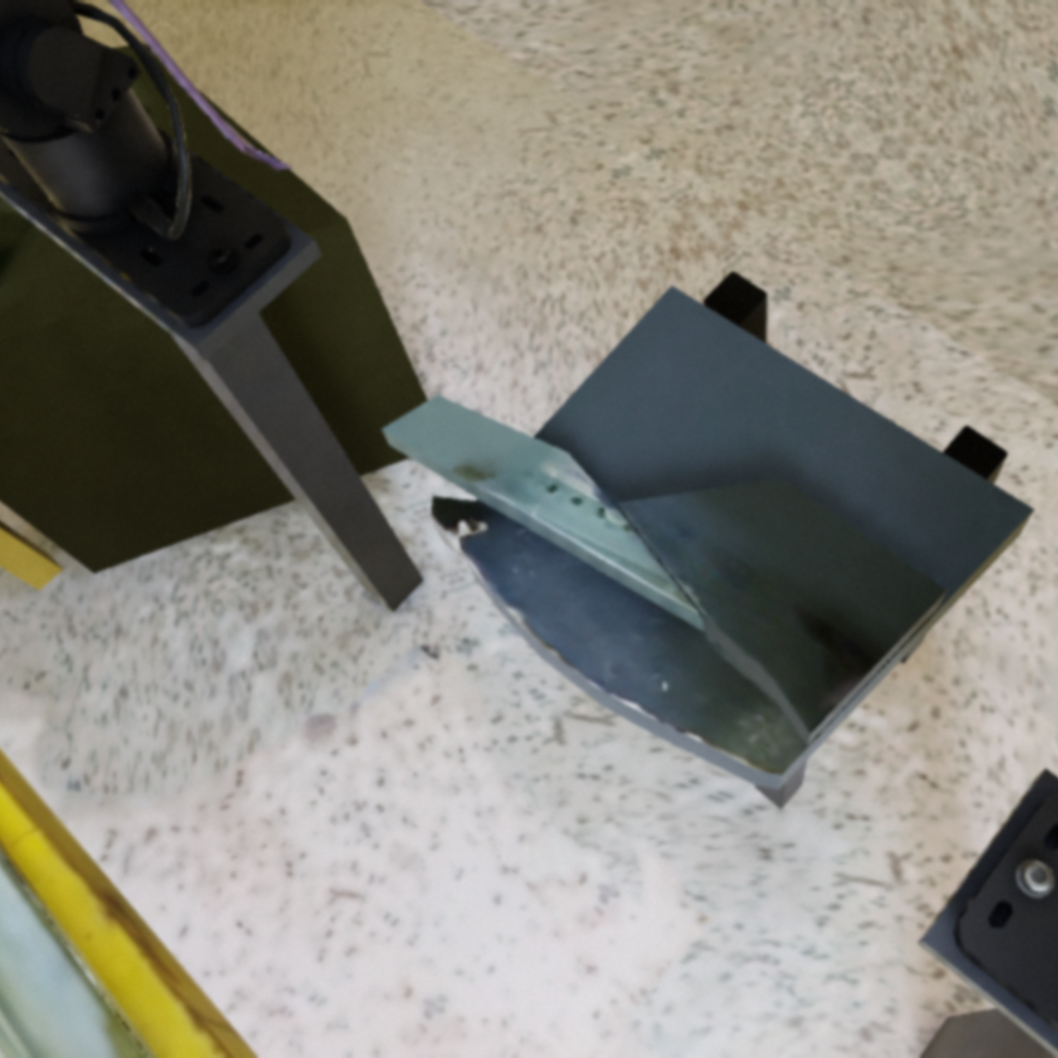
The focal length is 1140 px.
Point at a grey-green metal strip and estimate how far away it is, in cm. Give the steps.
Pixel: (599, 531)
Edge pixels: (539, 534), (579, 466)
Size in the image = √((579 − 539)² + (534 − 466)²) = 79 px
Actual size ≈ 4.3 cm
Depth = focal length × actual size ÷ size in the image = 1140 × 4.3 ÷ 79 = 62.1 cm
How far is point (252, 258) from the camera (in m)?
0.548
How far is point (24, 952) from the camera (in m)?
0.431
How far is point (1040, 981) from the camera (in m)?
0.386
